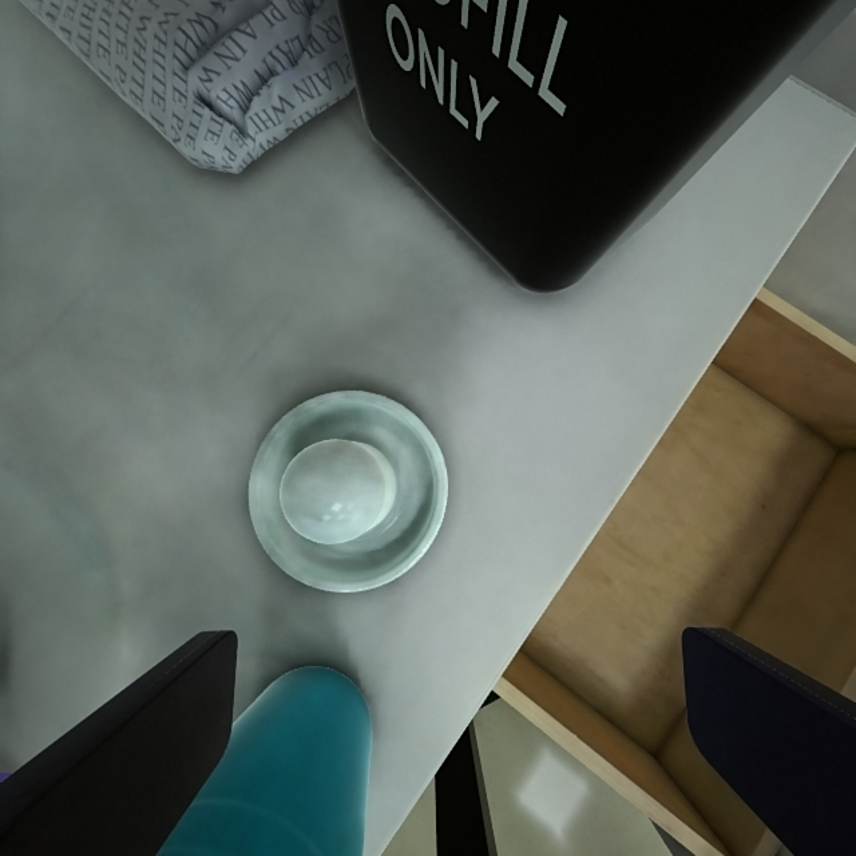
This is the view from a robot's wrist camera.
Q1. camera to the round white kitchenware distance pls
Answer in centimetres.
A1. The round white kitchenware has a depth from the camera of 12.1 centimetres.

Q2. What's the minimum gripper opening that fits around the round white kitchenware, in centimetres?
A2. The width of the round white kitchenware is 9.7 centimetres.

